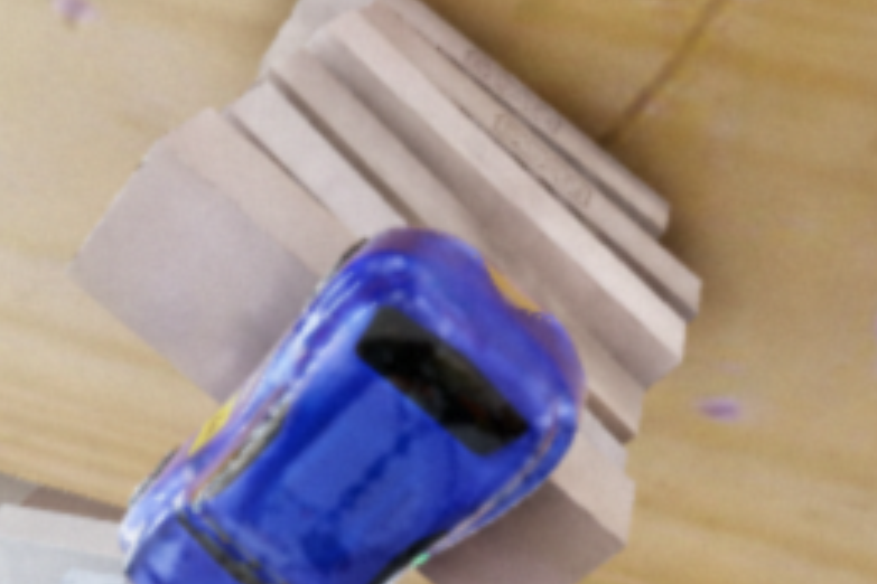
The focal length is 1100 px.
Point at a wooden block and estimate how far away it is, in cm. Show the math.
Position in the image: (656, 260)
Edges: (370, 0), (698, 307)
Apparent span = √((698 - 370)² + (307 - 0)²) = 449 px
Real span ≈ 7.6 cm
Distance = focal length × real span / apparent span = 1100 × 7.6 / 449 = 18.6 cm
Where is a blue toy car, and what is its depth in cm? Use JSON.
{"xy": [414, 424], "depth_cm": 11.2}
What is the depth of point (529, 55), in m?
0.201
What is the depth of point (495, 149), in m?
0.177
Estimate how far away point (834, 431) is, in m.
0.220
